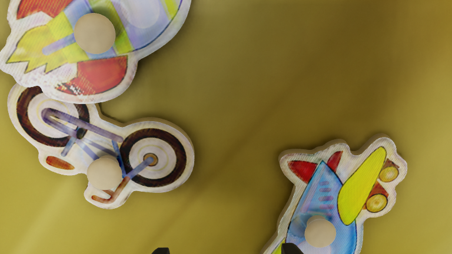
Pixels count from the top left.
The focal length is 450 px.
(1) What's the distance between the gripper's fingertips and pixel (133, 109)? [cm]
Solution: Roughly 7cm
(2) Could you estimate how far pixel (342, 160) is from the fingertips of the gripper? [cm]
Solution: Roughly 8cm
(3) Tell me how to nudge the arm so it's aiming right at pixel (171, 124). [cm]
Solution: Left by 2cm / up by 1cm
